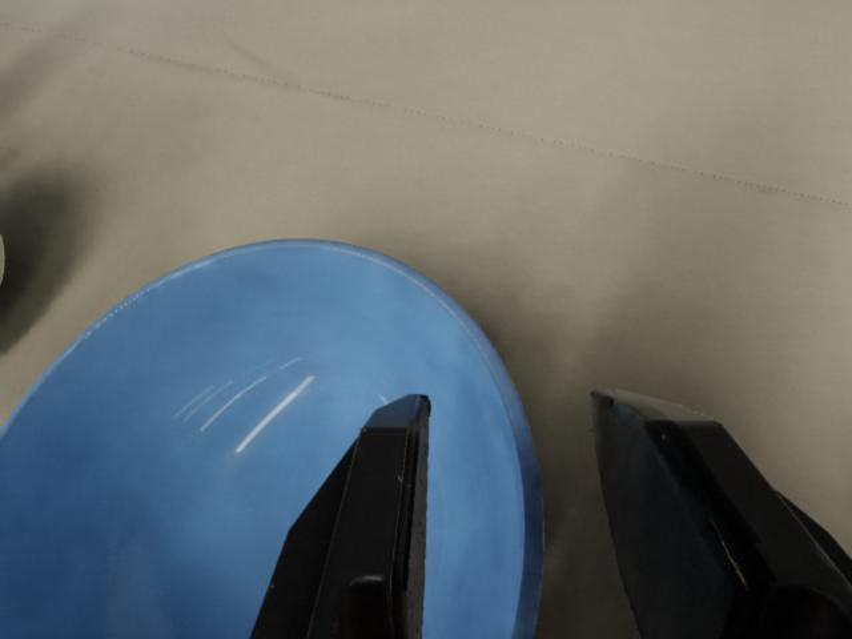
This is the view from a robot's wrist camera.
1. Needed: the hand-frame displacement taking the fingertips to the point at (x=322, y=129). (Unit: centimeters) Roughly is fine. Digits only. Positive means right and up and forward.
(-7, 4, 17)
2. Need the left-right offset of the point at (x=388, y=301) wrt the fingertips. (Unit: centimeters) Roughly is fine. Digits only. Positive means right.
-3
3. Must the jaws be moved left so they line up with the point at (x=526, y=298)?
No
